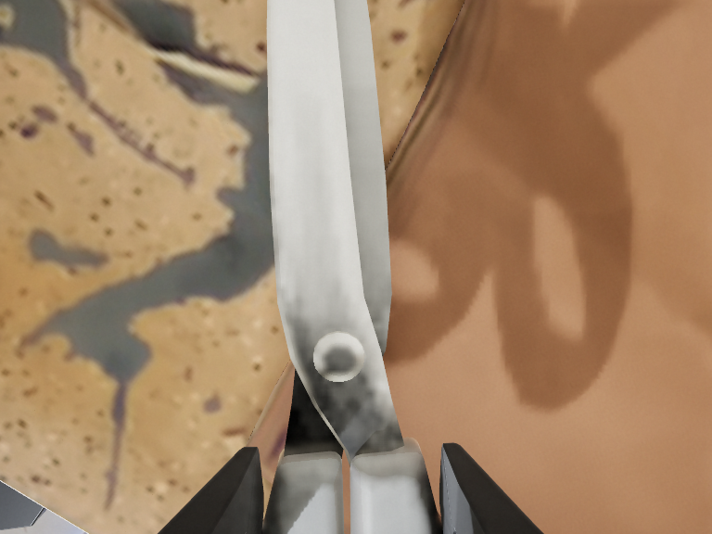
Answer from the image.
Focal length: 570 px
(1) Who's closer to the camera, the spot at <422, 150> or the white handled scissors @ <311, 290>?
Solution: Pretty sure it's the white handled scissors @ <311, 290>.
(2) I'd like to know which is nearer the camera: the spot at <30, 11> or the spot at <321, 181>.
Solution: It's the spot at <321, 181>.
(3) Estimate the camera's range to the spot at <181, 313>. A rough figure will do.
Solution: Roughly 0.16 m.
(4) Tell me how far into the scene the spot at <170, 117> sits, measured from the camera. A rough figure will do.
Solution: It's about 0.15 m away.
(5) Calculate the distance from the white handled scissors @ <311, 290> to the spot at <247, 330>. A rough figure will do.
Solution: The distance is about 0.07 m.
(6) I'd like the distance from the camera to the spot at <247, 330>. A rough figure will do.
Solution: Its depth is about 0.16 m.
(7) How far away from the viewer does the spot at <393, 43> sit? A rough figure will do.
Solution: The spot at <393, 43> sits about 0.14 m away.
